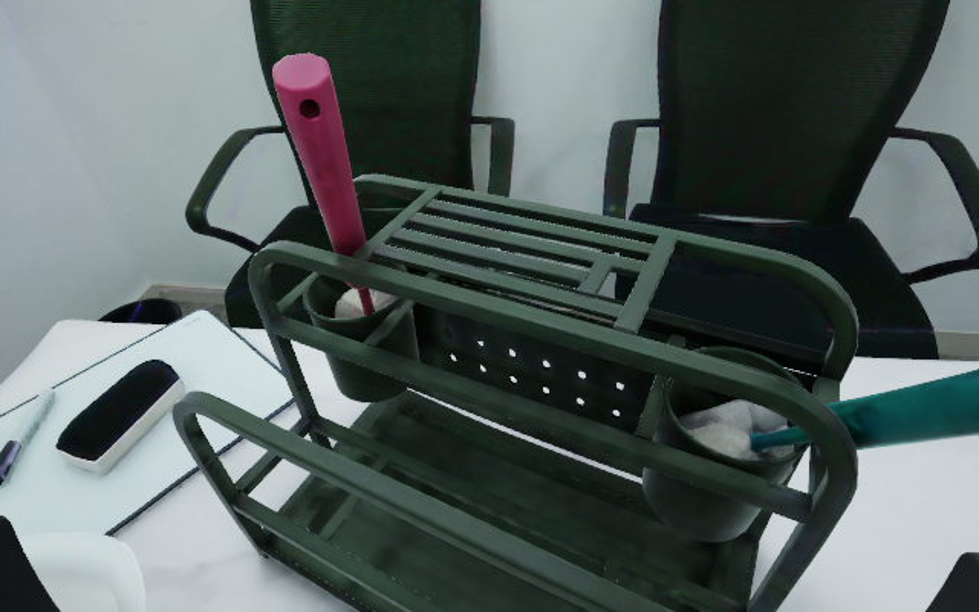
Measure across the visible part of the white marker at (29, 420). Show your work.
Real span ~ 6.5 cm
Endpoints: (15, 442), (51, 388)
Span in pixels = sqrt((51 - 15)**2 + (442 - 388)**2) = 65 px
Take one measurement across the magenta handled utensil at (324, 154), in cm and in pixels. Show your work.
Real span ~ 2.1 cm
Endpoints: (301, 161), (347, 148)
Span in pixels = sqrt((347 - 301)**2 + (161 - 148)**2) = 48 px
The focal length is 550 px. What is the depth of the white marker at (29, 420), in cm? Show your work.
Depth = focal length * real span / span in pixels = 550 * 6.5 / 65 = 55.0 cm
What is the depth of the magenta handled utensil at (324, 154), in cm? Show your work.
Depth = focal length * real span / span in pixels = 550 * 2.1 / 48 = 24.1 cm
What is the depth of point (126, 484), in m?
0.494
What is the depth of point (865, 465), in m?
0.476
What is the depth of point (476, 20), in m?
1.052
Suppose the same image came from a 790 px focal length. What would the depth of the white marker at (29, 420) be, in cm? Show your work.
Depth = focal length * real span / span in pixels = 790 * 6.5 / 65 = 79.0 cm
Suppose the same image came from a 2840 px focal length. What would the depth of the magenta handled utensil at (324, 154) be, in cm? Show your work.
Depth = focal length * real span / span in pixels = 2840 * 2.1 / 48 = 124.2 cm
